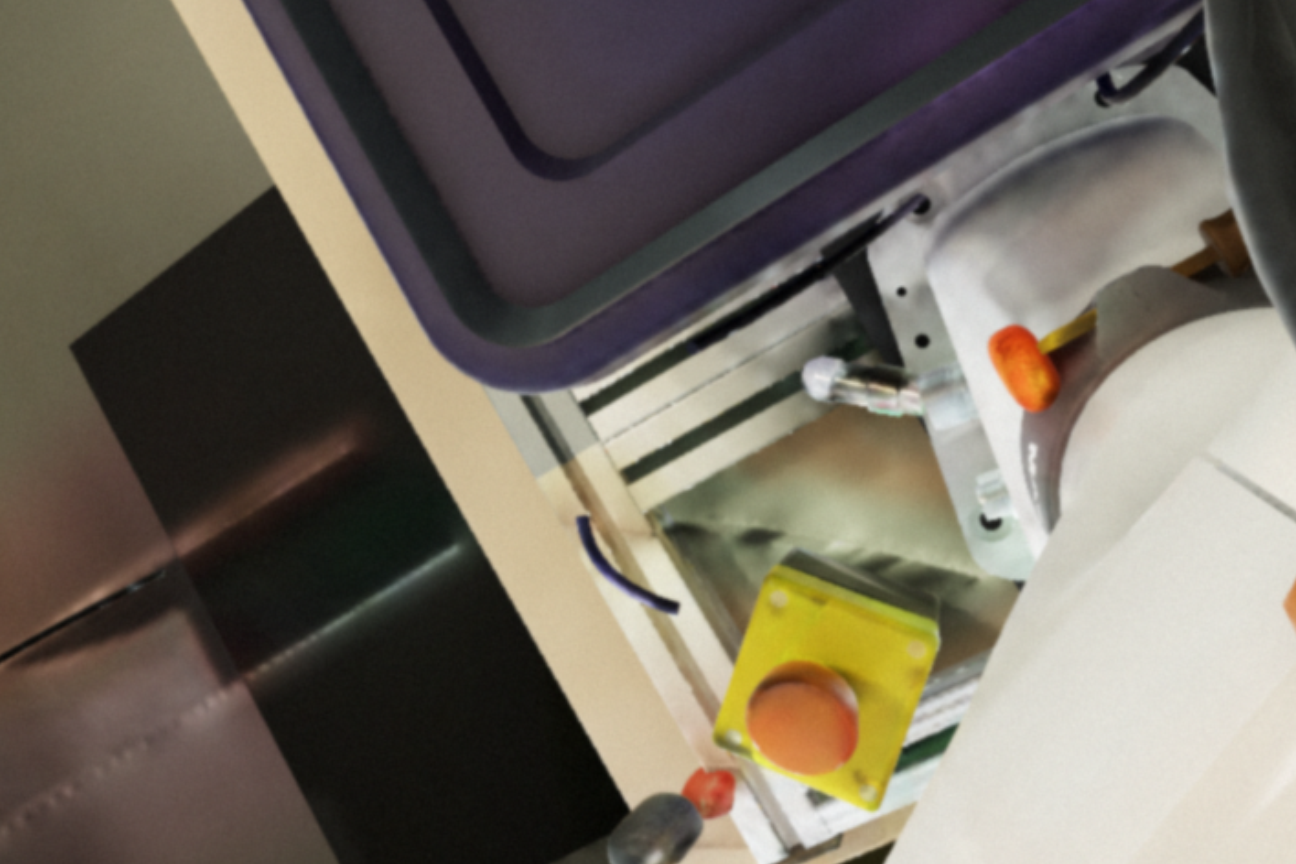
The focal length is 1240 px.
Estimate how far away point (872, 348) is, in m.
0.545
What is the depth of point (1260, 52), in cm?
17.6
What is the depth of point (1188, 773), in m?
0.155
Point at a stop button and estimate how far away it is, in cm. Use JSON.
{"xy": [841, 637], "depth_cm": 49.2}
